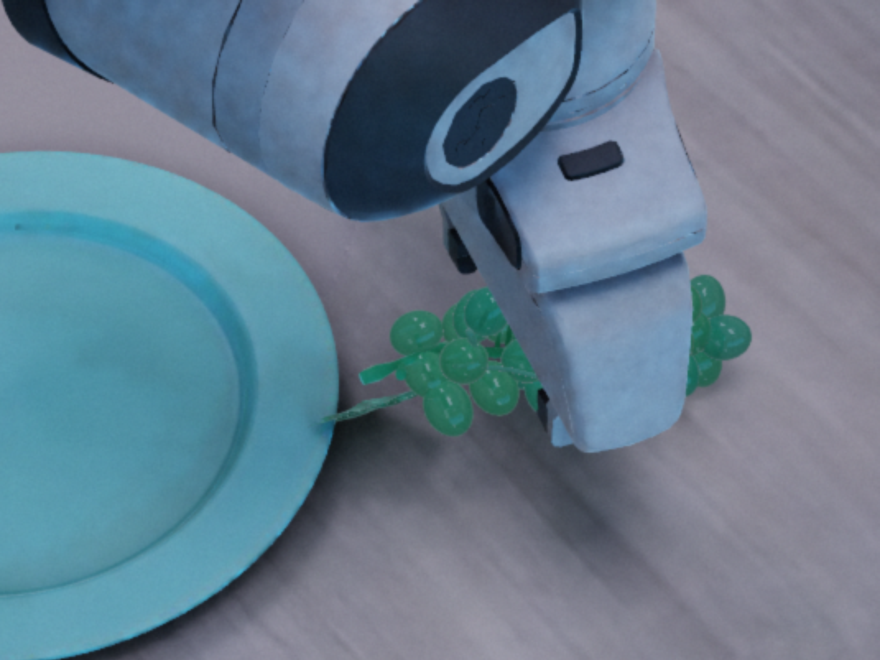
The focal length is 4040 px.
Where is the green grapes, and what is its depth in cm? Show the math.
Pixel: (435, 369)
Opposite edges: (400, 316), (437, 430)
Apparent size = sqrt((437 - 400)**2 + (430 - 316)**2) = 120 px
Real size ~ 4.4 cm
Distance from the camera = focal length * real size / apparent size = 4040 * 4.4 / 120 = 148.1 cm
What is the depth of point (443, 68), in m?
1.220
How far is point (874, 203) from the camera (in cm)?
155.2
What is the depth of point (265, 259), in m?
1.540
